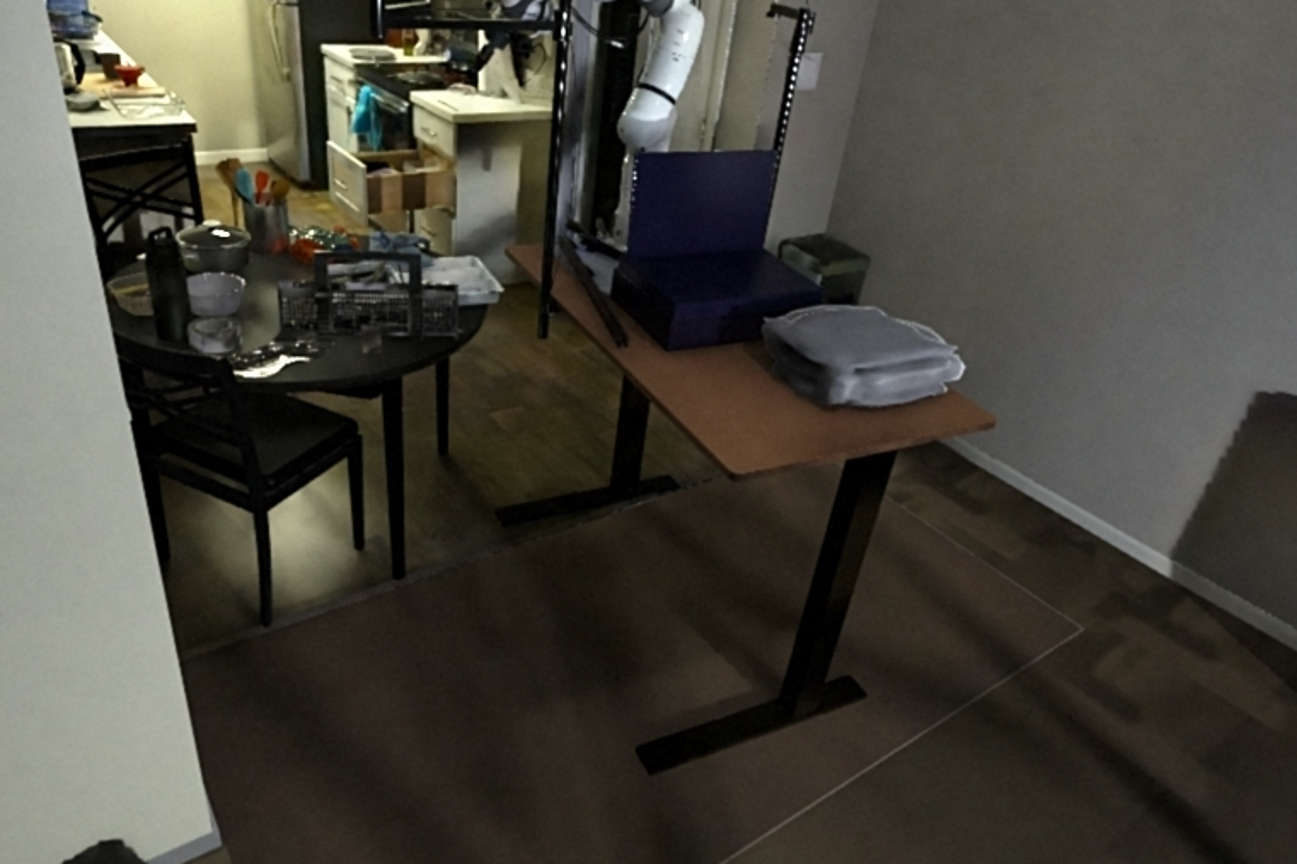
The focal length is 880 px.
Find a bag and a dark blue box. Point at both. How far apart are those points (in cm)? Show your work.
Bag: pixel (871, 377), depth ≈ 180.5 cm
Dark blue box: pixel (721, 200), depth ≈ 217.2 cm
Offset in the image plane ≈ 52.3 cm
Depth offset = 217.2 − 180.5 = 36.7 cm
Total distance = √(offset in the image plane² + depth offset²) = √(52.3² + 36.7²) = 63.9 cm
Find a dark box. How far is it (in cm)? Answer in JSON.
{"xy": [648, 311], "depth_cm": 204.5}
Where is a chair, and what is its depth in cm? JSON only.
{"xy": [261, 435], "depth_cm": 236.6}
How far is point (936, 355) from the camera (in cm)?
190.8
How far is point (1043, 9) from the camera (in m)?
2.925
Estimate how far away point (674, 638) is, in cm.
249.5
